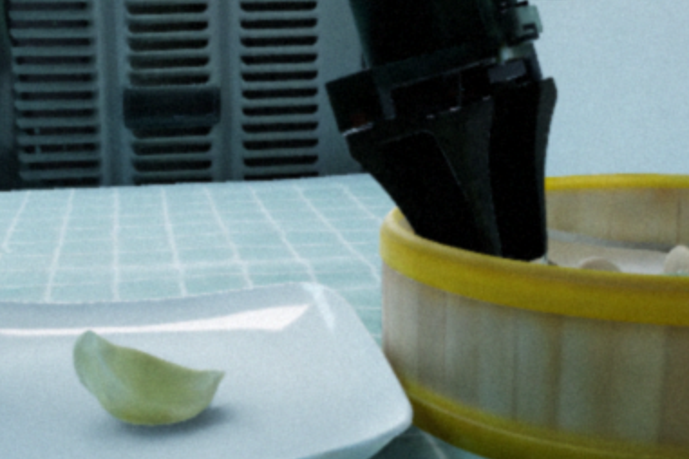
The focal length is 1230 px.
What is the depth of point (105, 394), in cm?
45.9
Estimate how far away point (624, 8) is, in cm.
85.6
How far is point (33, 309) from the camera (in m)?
0.601
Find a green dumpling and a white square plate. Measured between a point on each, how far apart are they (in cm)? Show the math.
Green dumpling: at (176, 394), depth ≈ 46.4 cm
White square plate: at (311, 385), depth ≈ 51.7 cm
Difference in the image plane ≈ 5.4 cm
Depth difference = 51.7 − 46.4 = 5.3 cm
Distance = √(difference in the image plane² + depth difference²) = √(5.4² + 5.3²) = 7.6 cm
